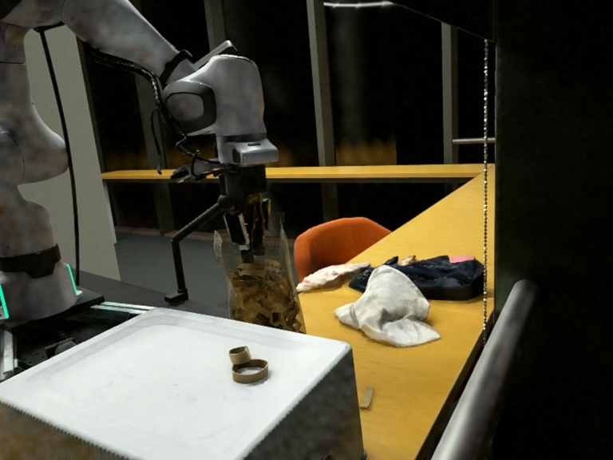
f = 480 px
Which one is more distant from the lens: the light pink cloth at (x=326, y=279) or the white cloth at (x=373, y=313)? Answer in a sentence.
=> Of the light pink cloth at (x=326, y=279) and the white cloth at (x=373, y=313), the one farther from the camera is the light pink cloth.
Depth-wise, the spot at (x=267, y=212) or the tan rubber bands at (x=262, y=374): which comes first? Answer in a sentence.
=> When the spot at (x=267, y=212) and the tan rubber bands at (x=262, y=374) are compared by distance to the camera, the closer is the tan rubber bands at (x=262, y=374).
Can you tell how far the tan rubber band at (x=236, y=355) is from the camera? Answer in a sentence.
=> The distance between the lens and the tan rubber band at (x=236, y=355) is 55.5 cm.
